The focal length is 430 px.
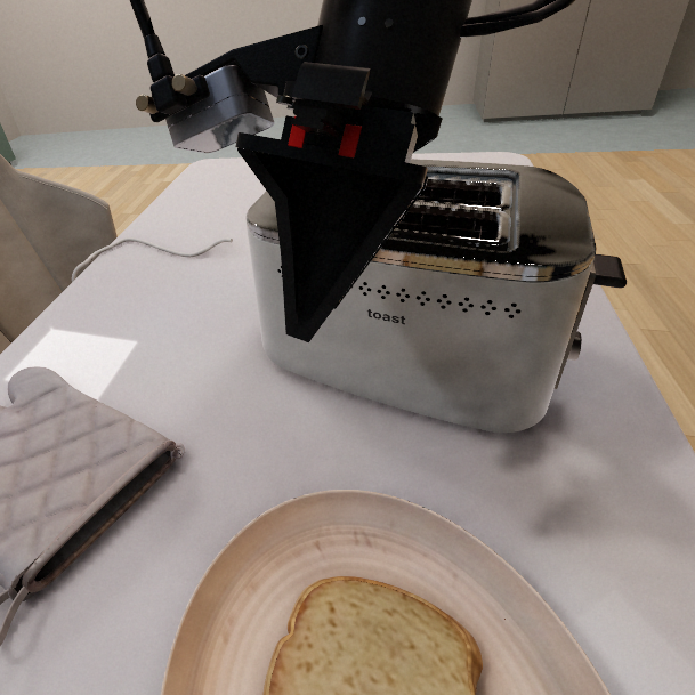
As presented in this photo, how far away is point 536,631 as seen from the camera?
33.5 cm

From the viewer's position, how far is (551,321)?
359mm

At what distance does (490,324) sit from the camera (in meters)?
0.36

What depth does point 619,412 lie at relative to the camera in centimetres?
47.5

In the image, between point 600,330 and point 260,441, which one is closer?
point 260,441

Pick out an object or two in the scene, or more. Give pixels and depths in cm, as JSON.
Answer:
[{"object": "grey quilted oven mitt", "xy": [26, 467], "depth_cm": 34.8}]

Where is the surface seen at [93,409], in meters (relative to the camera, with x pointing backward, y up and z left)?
(-0.393, -0.057, 0.252)

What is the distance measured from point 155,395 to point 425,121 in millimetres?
394

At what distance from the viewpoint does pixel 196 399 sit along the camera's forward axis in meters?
0.45

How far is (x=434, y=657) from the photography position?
0.31m

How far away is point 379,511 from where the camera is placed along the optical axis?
0.37 m

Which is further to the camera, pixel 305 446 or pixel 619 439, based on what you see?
pixel 619 439

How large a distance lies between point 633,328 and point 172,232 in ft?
4.89

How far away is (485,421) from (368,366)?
101 mm

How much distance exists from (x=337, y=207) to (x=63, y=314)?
1.783 feet

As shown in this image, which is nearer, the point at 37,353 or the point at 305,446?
the point at 305,446

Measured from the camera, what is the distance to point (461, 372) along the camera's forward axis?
40.1cm

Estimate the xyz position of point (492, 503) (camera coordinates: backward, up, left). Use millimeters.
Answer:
(-409, -102, -90)
